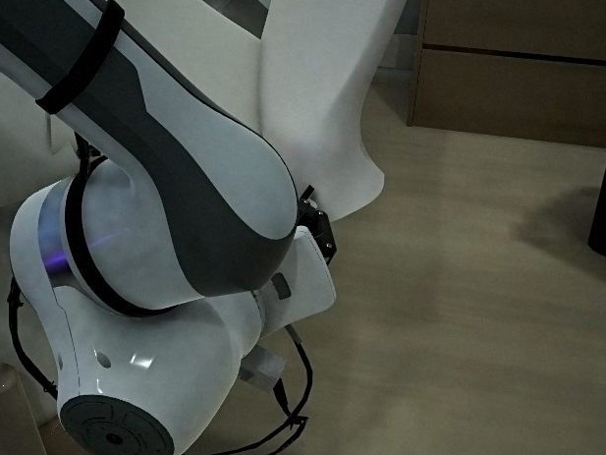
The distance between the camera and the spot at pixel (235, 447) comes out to 1.25 m.
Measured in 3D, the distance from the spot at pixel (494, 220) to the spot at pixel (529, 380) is 0.59 m.
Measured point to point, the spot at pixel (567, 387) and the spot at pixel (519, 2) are 1.21 m apart.
